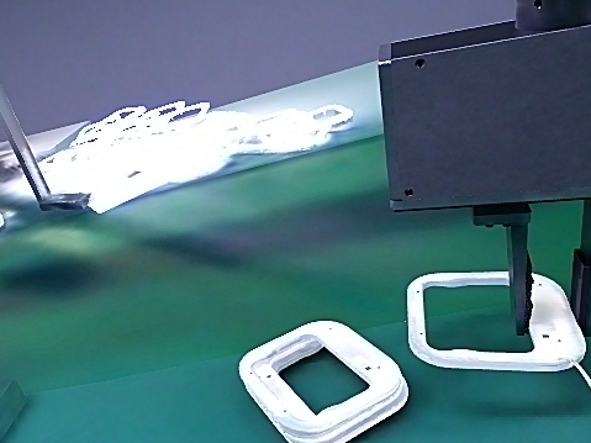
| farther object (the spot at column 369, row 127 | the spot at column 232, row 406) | The spot at column 369, row 127. |
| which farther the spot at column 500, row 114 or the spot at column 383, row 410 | The spot at column 383, row 410. |
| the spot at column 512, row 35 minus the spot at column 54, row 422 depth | -5.6 inches. |
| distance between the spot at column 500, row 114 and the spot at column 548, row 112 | 0.8 inches. |
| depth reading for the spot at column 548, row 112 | 11.2 inches. |
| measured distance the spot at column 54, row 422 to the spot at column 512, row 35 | 16.5 inches. |
